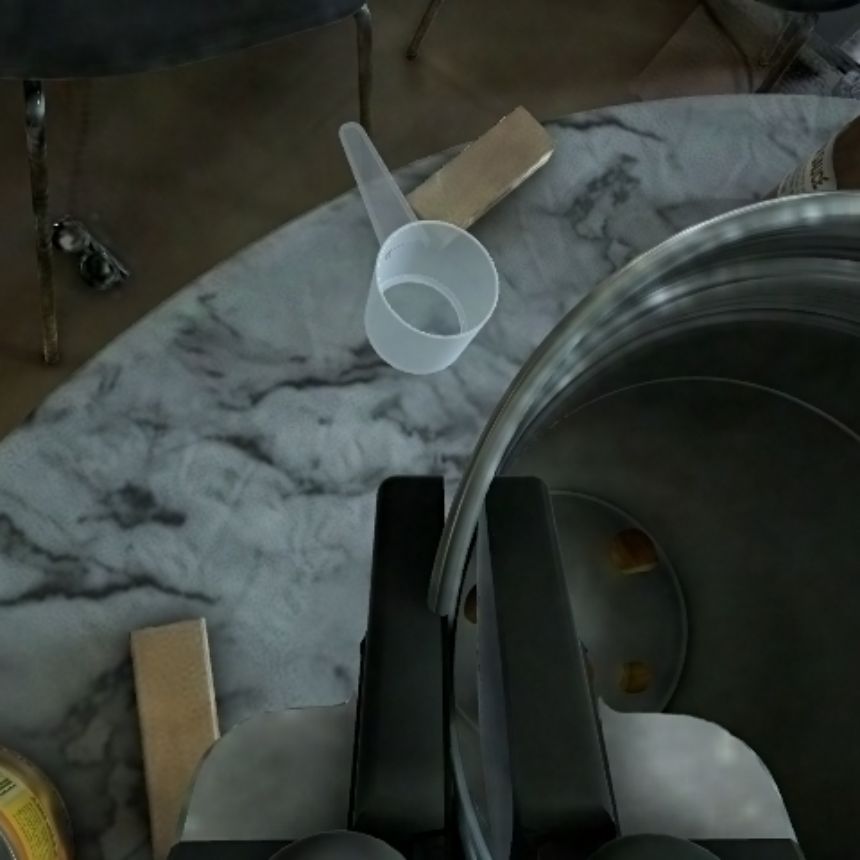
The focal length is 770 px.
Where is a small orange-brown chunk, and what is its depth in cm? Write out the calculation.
Location: (631, 543)
Edges: (626, 528), (640, 571)
Size in the image = √((640 - 626)² + (571 - 528)²) = 45 px
Physical size ≈ 1.0 cm
Distance from the camera = focal length · physical size / size in the image = 770 · 1.0 / 45 = 17.1 cm
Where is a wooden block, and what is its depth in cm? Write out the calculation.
Location: (454, 196)
Edges: (463, 150), (501, 198)
Size in the image = √((501 - 463)² + (198 - 150)²) = 61 px
Physical size ≈ 2.6 cm
Distance from the camera = focal length · physical size / size in the image = 770 · 2.6 / 61 = 32.8 cm
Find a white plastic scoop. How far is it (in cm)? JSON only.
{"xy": [436, 312], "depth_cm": 33.3}
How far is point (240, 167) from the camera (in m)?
1.140
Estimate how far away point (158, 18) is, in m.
0.670
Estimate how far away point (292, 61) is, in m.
1.197
